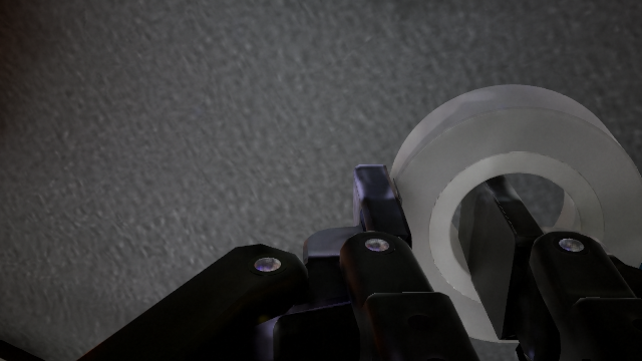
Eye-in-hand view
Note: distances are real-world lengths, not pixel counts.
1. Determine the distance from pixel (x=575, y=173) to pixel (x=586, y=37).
About 0.131 meters
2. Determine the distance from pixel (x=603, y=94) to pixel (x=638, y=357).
About 0.203 meters
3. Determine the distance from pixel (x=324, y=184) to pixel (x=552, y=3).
About 0.107 meters
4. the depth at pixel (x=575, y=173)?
About 0.155 meters
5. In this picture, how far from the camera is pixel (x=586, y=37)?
About 0.270 meters
